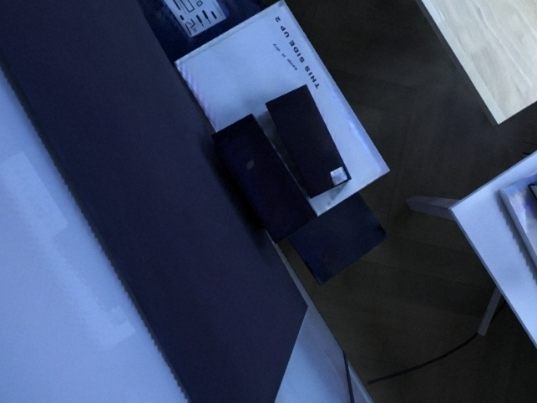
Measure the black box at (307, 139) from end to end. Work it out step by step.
Real size ≈ 20.2 cm
Endpoints: (285, 93), (330, 188)
Size in the image = √((330 - 285)² + (188 - 93)²) = 105 px
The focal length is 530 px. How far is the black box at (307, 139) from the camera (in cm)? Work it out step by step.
Depth = focal length · real size / size in the image = 530 · 20.2 / 105 = 102.0 cm
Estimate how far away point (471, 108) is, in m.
1.681
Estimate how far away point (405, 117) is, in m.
1.667
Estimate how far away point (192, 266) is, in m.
0.613
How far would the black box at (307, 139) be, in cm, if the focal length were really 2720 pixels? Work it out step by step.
Depth = focal length · real size / size in the image = 2720 · 20.2 / 105 = 523.3 cm
